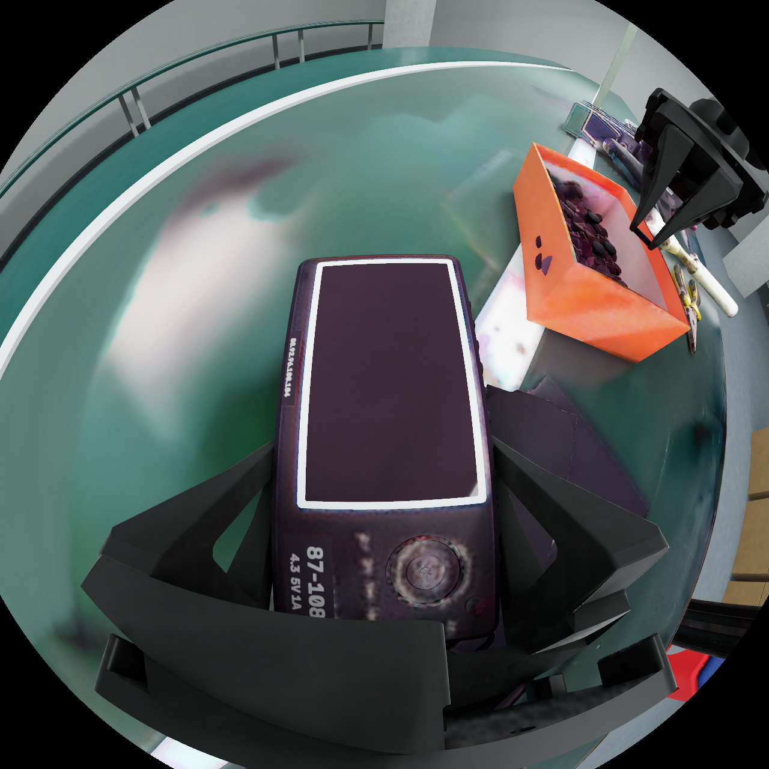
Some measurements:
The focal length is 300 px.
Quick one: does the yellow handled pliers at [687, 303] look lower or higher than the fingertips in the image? higher
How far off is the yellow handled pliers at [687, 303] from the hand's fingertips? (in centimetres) 39.8
